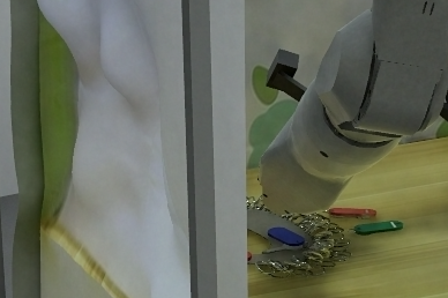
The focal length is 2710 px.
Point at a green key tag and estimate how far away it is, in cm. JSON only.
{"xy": [390, 226], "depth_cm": 314.5}
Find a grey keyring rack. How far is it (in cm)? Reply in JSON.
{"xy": [270, 220], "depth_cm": 317.6}
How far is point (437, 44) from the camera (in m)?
2.473
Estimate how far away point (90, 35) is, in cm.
304.4
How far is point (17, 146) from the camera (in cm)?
318.5
